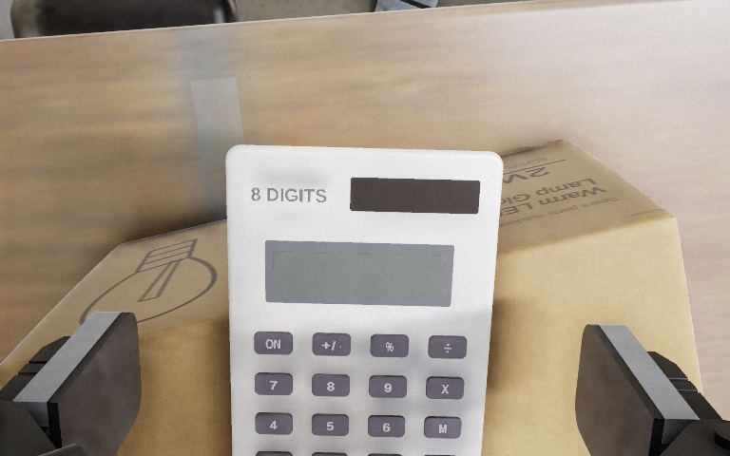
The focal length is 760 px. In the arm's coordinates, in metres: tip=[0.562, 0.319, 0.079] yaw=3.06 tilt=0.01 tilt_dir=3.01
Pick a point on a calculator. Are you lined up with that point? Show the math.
Calculator: at (398, 313)
Spot straight below the gripper: (360, 338)
Error right in the image ≈ 0.008 m
Error up in the image ≈ 0.007 m
Image right, in the arm's axes = (cos(yaw), sin(yaw)) = (cos(3.06), sin(3.06)) = (-0.997, 0.082)
Image up, in the arm's axes = (-sin(yaw), cos(yaw)) = (-0.082, -0.997)
Move = error right × image right + error up × image up = 0.008 × (-0.997, 0.082) + 0.007 × (-0.082, -0.997) = (-0.009, -0.006) m
Target = tip + move = (0.562, 0.319) + (-0.009, -0.006) = (0.553, 0.313) m
Length of the move = √((-0.009)² + (-0.006)²) = 0.011 m
Lined up (within 0.02 m)? 0.011 < 0.02, so yes
